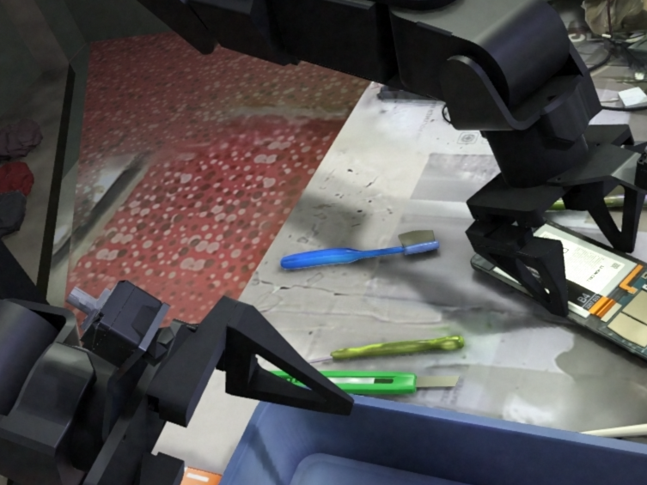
Prompt: So how far away from us is the green utility knife at (x=388, y=383) in this picture?
Response: Its depth is about 53.2 cm.

Prompt: So how far away from us is the point at (x=152, y=380) in this picture?
Response: Its depth is about 35.3 cm.

Prompt: So how far away from us is the yellow green screwdriver at (x=382, y=348) in this picture?
Response: Its depth is about 55.3 cm.

Prompt: So how far away from us is the point at (x=351, y=1) in this picture?
Response: Its depth is about 50.6 cm.

Prompt: So how far away from us is the point at (x=462, y=330) in this picture?
Response: Its depth is about 55.8 cm.

Prompt: So how far away from us is the point at (x=311, y=113) in this picture?
Response: Its depth is about 240.4 cm.

Prompt: Quick one: depth of the point at (x=488, y=484)?
Response: Maybe 45.3 cm.

Prompt: Is it the point at (x=422, y=85) or the point at (x=262, y=318) that's farther from the camera?
Response: The point at (x=422, y=85), it's more distant.

